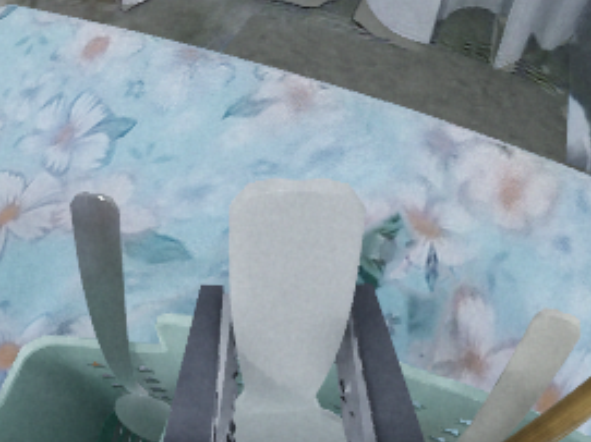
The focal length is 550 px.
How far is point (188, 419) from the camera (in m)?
0.08
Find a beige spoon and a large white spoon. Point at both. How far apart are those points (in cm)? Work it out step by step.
Beige spoon: at (498, 410), depth ≈ 13.4 cm
Large white spoon: at (284, 227), depth ≈ 8.0 cm
Gap across the image ≈ 8.3 cm
Depth gap = 13.4 - 8.0 = 5.4 cm
Total distance = sqrt(gap across the image^2 + depth gap^2) = sqrt(8.3^2 + 5.4^2) = 9.9 cm
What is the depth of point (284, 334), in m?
0.09
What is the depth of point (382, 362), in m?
0.09
